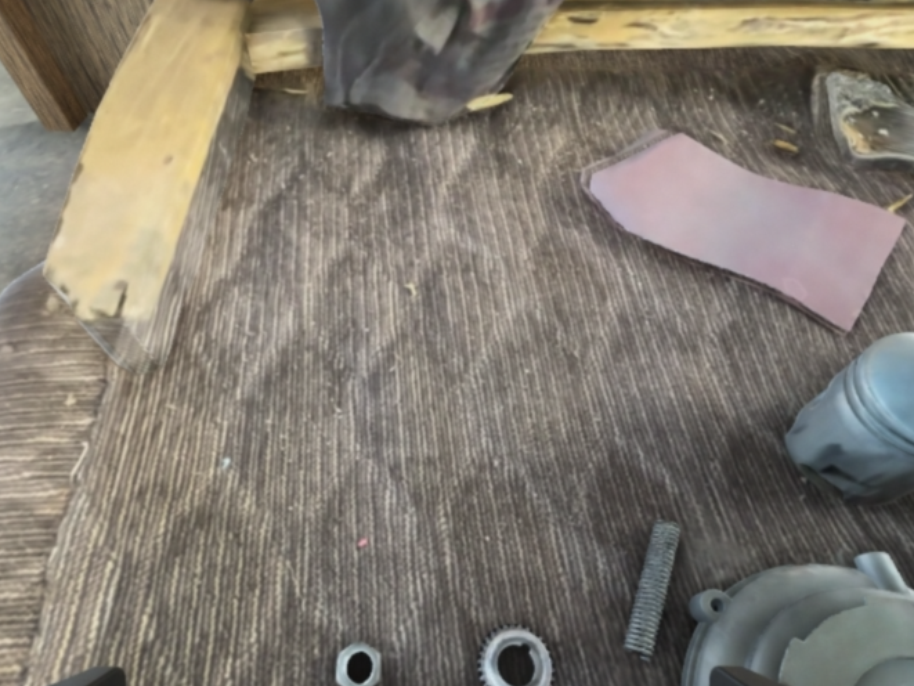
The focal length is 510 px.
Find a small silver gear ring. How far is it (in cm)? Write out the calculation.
Position in the image: (516, 657)
Edges: (478, 667), (554, 667)
Span in the image = 554 - 478 = 76 px
Real span ≈ 3.4 cm
Depth = focal length × real span / span in the image = 510 × 3.4 / 76 = 22.8 cm
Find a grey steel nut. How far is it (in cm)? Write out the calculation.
Position in the image: (358, 663)
Edges: (336, 668), (381, 668)
Span in the image = 381 - 336 = 45 px
Real span ≈ 2.0 cm
Depth = focal length × real span / span in the image = 510 × 2.0 / 45 = 22.7 cm
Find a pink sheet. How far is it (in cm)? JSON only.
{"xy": [759, 212], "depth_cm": 34.5}
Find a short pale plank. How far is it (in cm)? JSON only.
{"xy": [170, 121], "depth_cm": 31.6}
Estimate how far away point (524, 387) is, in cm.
30.5
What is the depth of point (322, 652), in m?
0.234
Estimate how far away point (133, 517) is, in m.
0.246
